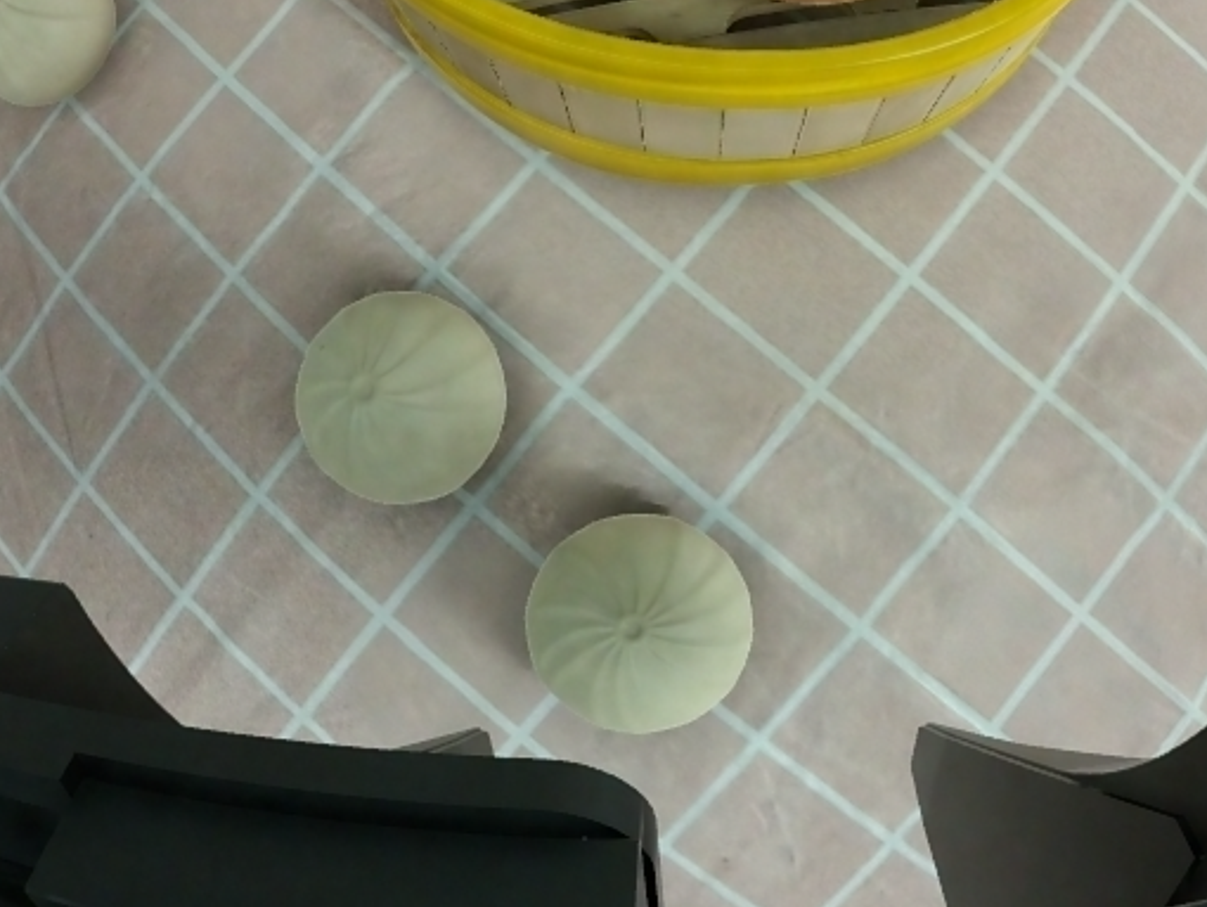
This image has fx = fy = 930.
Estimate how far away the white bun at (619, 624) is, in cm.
20.9
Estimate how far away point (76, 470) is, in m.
0.230
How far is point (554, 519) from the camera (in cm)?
23.0
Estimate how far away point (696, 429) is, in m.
0.231
